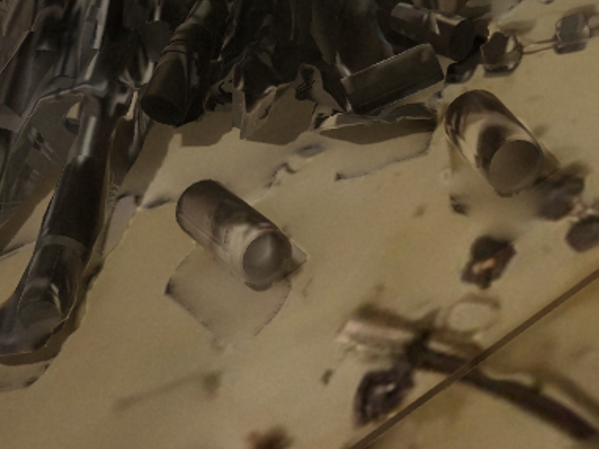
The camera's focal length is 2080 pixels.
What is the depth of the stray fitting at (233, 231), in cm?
92.4
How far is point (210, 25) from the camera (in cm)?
105.1
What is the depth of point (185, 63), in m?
1.030
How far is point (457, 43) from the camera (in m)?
1.045
